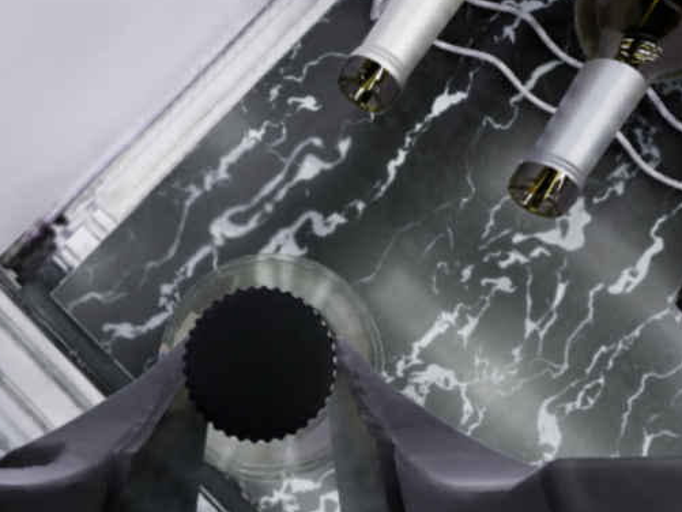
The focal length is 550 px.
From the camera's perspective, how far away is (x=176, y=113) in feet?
1.489

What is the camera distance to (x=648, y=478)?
0.124ft

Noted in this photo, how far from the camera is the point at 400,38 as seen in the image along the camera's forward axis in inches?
9.85

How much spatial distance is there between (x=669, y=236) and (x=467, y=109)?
0.166 metres

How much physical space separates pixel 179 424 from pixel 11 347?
348mm

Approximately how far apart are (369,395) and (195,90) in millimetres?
411

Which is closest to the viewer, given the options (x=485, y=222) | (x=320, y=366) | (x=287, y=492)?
(x=320, y=366)

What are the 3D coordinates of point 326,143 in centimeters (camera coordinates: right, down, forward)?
(-1.2, -8.2, 40.6)

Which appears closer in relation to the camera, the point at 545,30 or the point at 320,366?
the point at 320,366

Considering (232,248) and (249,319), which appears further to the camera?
(232,248)

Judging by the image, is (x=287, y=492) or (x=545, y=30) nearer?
(x=287, y=492)

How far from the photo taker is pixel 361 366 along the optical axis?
119mm

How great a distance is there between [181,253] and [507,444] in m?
0.263

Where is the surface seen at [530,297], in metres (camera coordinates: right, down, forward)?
(0.131, 0.029, 0.405)

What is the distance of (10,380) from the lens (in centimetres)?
38.4

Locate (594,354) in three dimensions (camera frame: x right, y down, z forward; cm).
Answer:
(17.3, 6.9, 40.4)

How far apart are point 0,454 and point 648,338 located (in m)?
0.463

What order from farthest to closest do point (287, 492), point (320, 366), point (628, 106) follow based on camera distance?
point (287, 492), point (628, 106), point (320, 366)

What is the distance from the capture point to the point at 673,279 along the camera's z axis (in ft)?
1.356

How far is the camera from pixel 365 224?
15.83 inches

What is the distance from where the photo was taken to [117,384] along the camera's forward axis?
0.397 m

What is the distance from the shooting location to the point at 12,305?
0.381 meters

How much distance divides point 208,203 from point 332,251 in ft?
0.315
